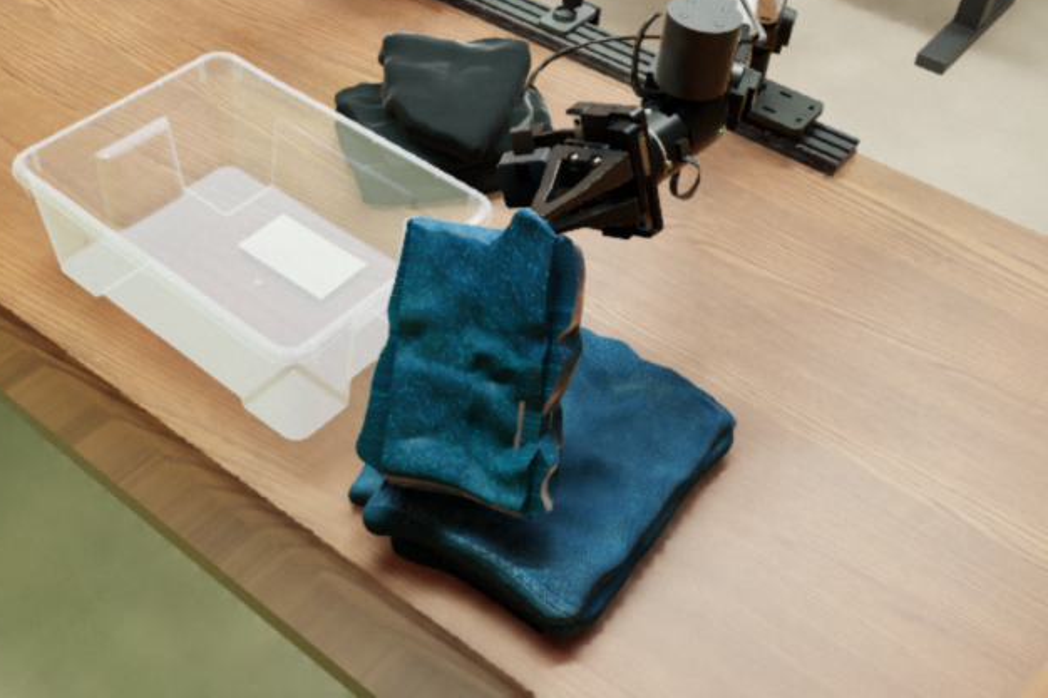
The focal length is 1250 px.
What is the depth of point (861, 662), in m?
0.965
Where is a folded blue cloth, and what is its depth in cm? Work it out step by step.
Pixel: (523, 297)
Endpoints: (451, 493), (507, 226)
Size in pixels = √((507 - 451)² + (493 - 226)²) = 273 px
Physical size ≈ 20.9 cm
Depth = focal length × physical size / size in pixels = 1250 × 20.9 / 273 = 95.7 cm
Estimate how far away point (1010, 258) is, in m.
1.311
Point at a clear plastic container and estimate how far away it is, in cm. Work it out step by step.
Pixel: (230, 201)
Endpoints: (149, 328), (317, 102)
Size in pixels = √((317 - 149)² + (328 - 102)²) = 282 px
Physical size ≈ 28.4 cm
Depth = focal length × physical size / size in pixels = 1250 × 28.4 / 282 = 125.9 cm
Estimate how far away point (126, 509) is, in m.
1.984
